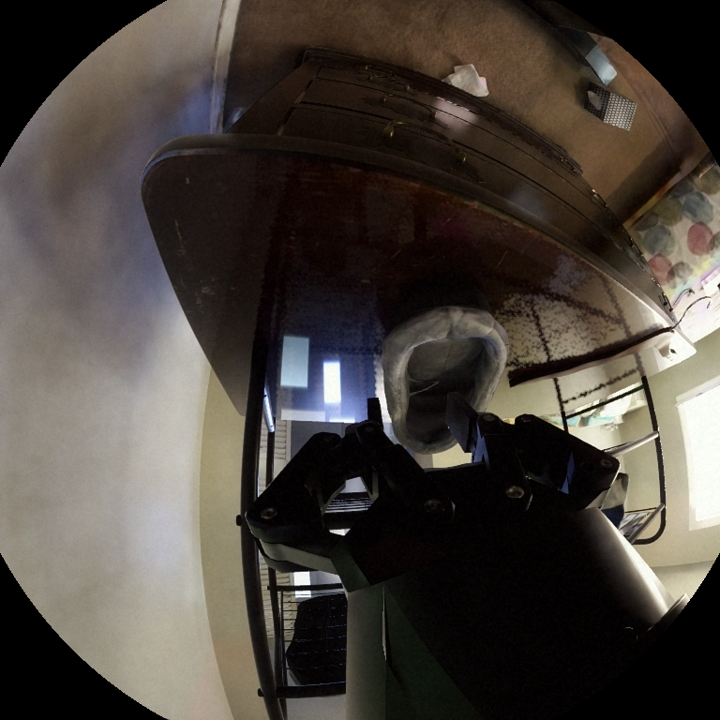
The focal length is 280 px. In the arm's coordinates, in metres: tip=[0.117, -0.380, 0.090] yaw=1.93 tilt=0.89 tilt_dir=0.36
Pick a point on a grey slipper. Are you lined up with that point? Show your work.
Grey slipper: at (426, 368)
Spot straight below the gripper: (407, 362)
Error right in the image: about 0.022 m
Error up in the image: about -0.038 m
Image right, in the arm's axes = (cos(yaw), sin(yaw)) = (cos(1.93), sin(1.93)) = (-0.352, 0.936)
Image up, in the arm's axes = (-sin(yaw), cos(yaw)) = (-0.936, -0.352)
Move = error right * image right + error up * image up = 0.022 * (-0.352, 0.936) + (-0.038) * (-0.936, -0.352) = (0.028, 0.034) m
Goal = tip + move = (0.117, -0.380) + (0.028, 0.034) = (0.145, -0.346) m
Length of the move = sqrt(0.028^2 + 0.034^2) = 0.044 m
Lined up (within 0.02 m)? 0.044 >= 0.02, so no
